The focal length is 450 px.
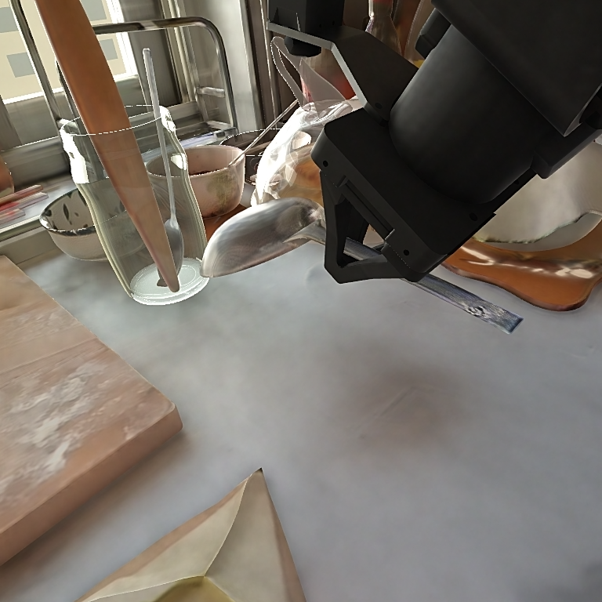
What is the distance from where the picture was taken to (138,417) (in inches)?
10.55

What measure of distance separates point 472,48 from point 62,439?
0.273 m

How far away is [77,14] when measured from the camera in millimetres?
313

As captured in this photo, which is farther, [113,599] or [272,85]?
[272,85]

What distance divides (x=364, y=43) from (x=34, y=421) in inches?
10.74

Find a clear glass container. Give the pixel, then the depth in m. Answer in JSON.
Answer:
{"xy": [163, 212], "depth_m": 0.345}

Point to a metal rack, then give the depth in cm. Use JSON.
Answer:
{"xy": [197, 140], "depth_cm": 61.2}

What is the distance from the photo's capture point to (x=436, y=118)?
157mm

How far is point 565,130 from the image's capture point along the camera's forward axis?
127 millimetres

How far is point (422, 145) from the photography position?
0.542 feet

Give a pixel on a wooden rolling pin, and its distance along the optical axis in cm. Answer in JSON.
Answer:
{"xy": [100, 88], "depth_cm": 32.7}

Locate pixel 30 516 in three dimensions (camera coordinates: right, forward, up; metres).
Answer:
(-0.133, 0.225, -0.106)

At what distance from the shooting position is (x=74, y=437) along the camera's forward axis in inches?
10.22

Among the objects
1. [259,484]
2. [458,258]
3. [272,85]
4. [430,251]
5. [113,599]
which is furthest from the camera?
[272,85]

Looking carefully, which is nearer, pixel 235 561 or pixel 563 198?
pixel 235 561

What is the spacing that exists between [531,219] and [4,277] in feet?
1.514

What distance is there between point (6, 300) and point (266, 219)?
0.847 feet

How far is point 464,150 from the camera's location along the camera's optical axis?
15.7cm

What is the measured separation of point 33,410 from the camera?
0.280m

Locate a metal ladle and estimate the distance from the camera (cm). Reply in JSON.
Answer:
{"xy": [297, 215], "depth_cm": 28.5}

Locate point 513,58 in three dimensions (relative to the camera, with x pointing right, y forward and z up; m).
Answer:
(0.058, 0.125, 0.067)
